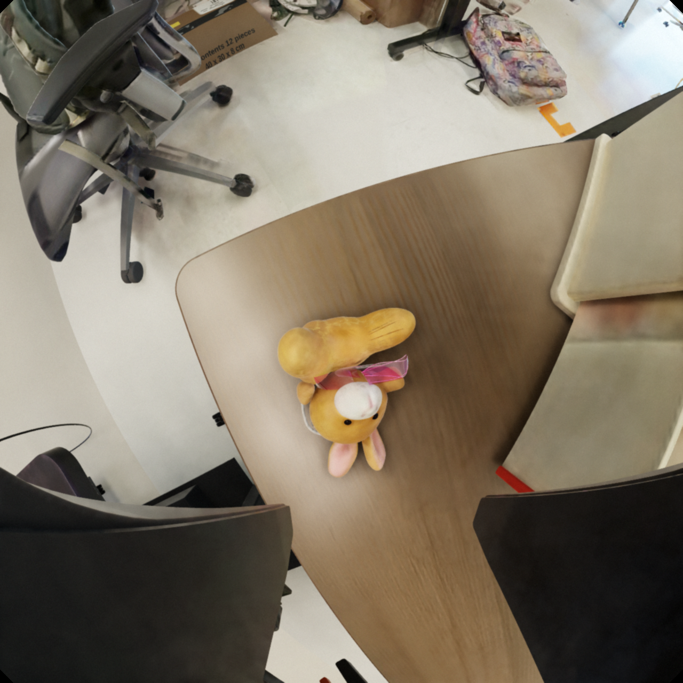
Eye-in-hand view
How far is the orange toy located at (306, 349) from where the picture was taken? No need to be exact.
12 centimetres

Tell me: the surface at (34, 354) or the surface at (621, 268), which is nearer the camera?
The surface at (621, 268)

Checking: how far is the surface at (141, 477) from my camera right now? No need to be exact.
87 centimetres

